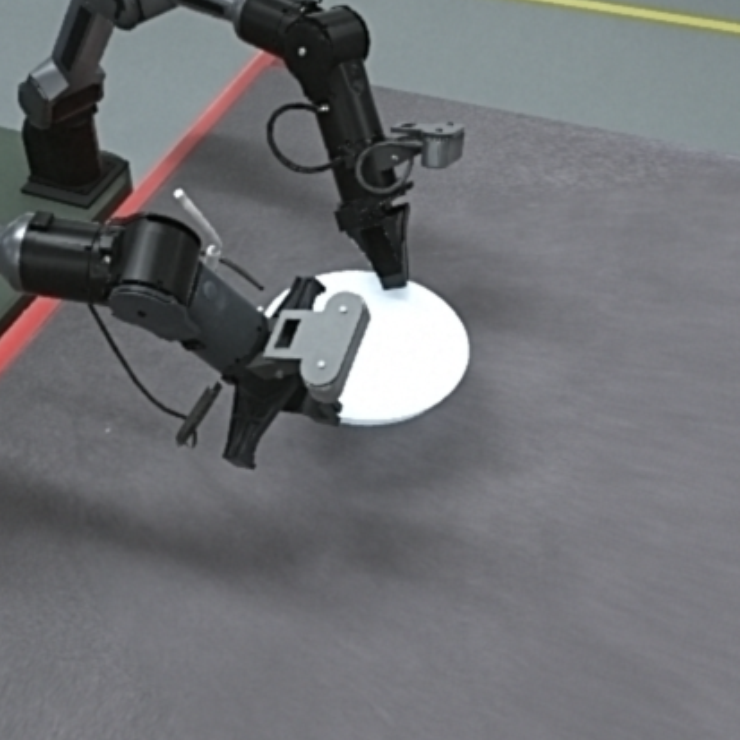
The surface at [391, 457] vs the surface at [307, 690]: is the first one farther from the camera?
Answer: yes
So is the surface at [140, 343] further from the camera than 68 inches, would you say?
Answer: no
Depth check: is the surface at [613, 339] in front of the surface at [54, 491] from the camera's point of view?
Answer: no
